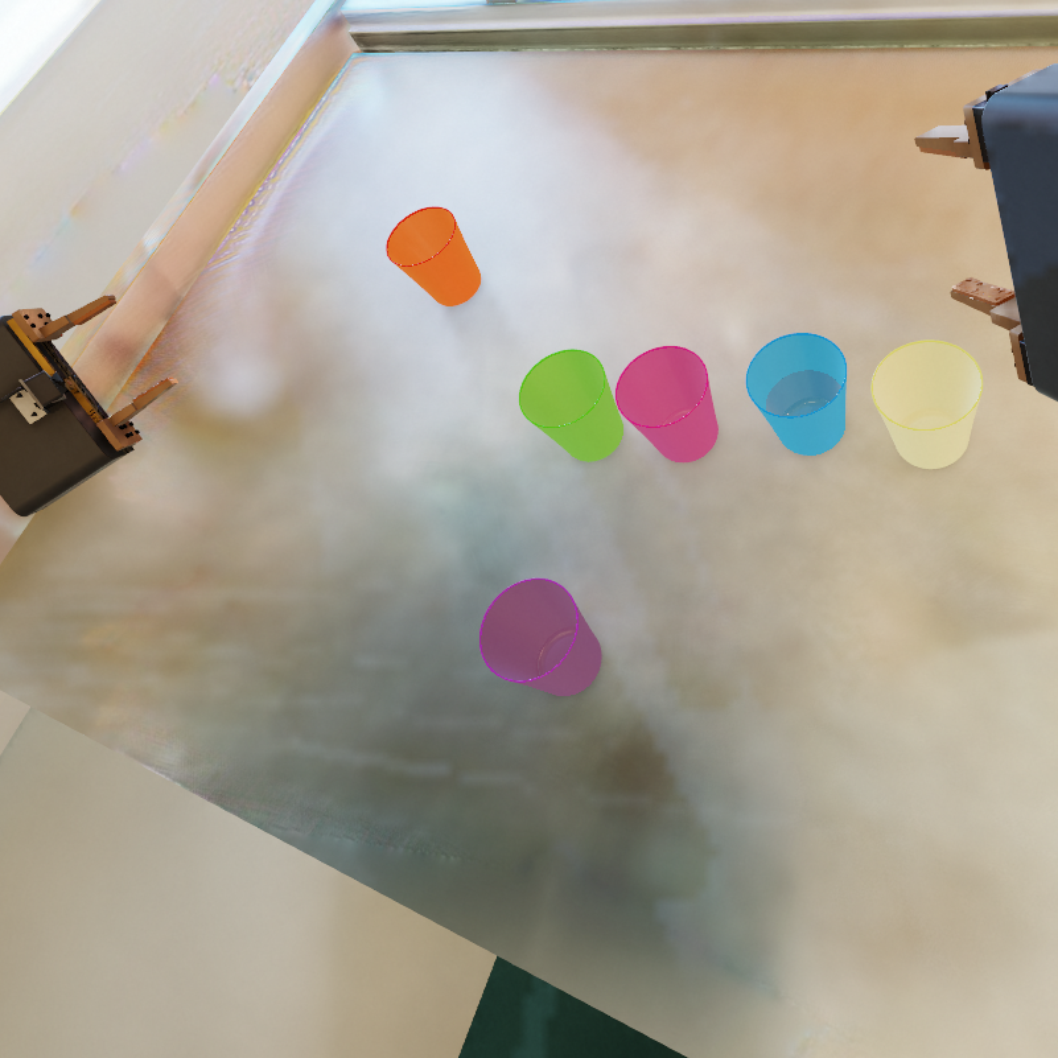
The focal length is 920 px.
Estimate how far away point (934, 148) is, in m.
0.424
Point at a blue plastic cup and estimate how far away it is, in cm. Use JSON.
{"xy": [806, 383], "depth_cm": 75.6}
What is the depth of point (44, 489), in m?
0.753
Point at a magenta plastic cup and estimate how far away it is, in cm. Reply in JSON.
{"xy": [675, 402], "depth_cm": 82.0}
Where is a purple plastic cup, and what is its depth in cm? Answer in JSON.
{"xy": [529, 650], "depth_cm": 73.8}
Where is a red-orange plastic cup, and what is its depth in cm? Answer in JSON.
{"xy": [444, 263], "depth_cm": 92.5}
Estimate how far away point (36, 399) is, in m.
0.709
